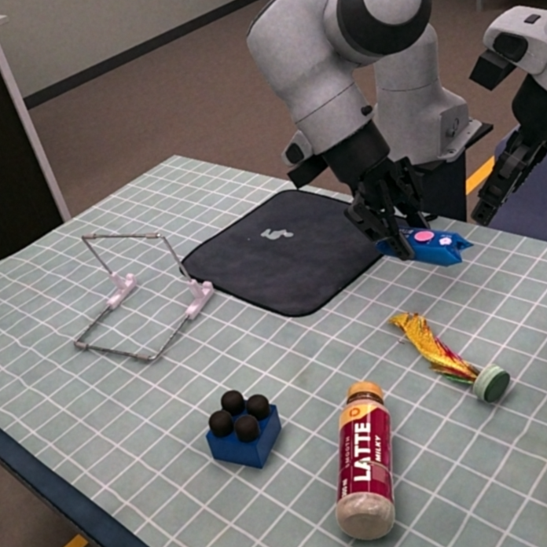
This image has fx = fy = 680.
Does the camera see the red coffee bottle at (370, 468) from a shorter distance than the blue snack packet at (444, 244)? Answer yes or no.
yes
Please tell me the depth of the wire rack at (206, 293) as seen from the camera. Report lengths in meters. Number only.
1.015
For this image, determine the depth of the black mat at (283, 262). Report lengths in meters. Number only.
1.068
